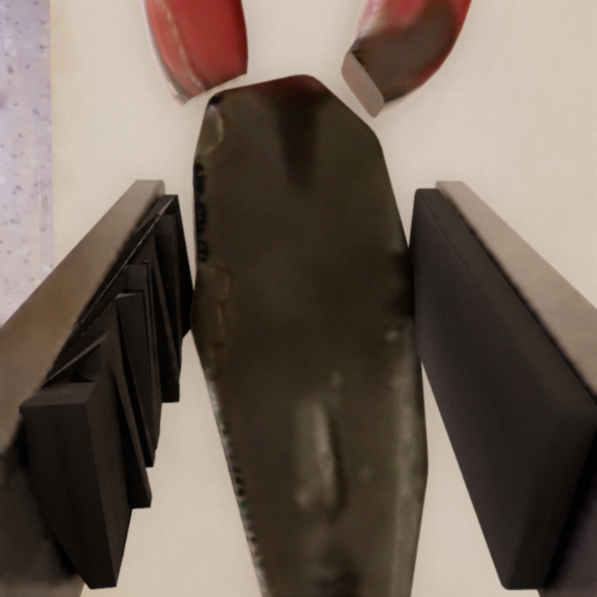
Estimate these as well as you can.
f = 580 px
<question>how far away is the surface at <106, 560> from the camera in this shot
Use a full sentence.</question>
<answer>The camera is separated from the surface at <106, 560> by 4.5 centimetres.</answer>
<question>Can you tell how far the red handled pliers at <310, 452> is from the camera? Use a full sentence.</question>
<answer>The camera depth at the red handled pliers at <310, 452> is 7.5 centimetres.</answer>
<question>Out of the surface at <459, 225> and the surface at <528, 354>, which is closer in? Use a full sentence.</question>
<answer>Looking at the surface at <459, 225> and the surface at <528, 354>, the camera sits closer to the surface at <528, 354>.</answer>
